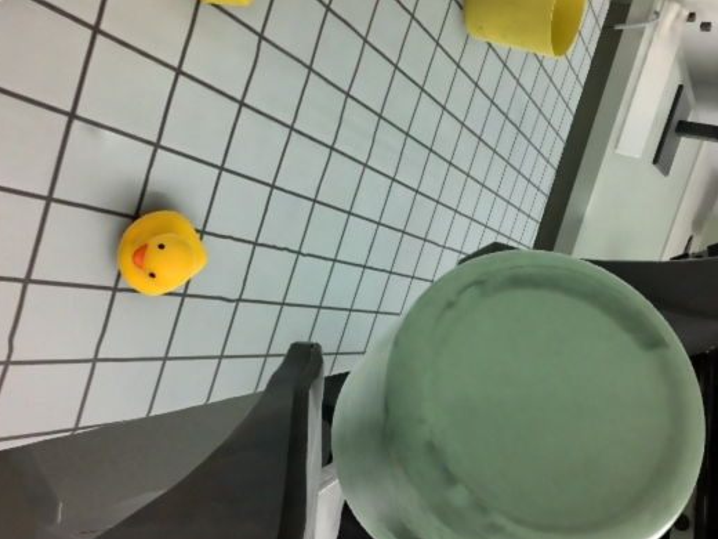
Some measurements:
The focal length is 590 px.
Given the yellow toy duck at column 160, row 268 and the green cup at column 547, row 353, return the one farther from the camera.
yellow toy duck

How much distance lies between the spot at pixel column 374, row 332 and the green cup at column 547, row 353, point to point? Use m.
0.451

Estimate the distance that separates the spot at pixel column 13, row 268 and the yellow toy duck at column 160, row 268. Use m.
0.063

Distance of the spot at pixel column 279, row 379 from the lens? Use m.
0.098

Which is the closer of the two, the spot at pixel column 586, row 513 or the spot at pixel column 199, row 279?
spot at pixel column 586, row 513

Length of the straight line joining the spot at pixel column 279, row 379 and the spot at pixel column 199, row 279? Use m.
0.267

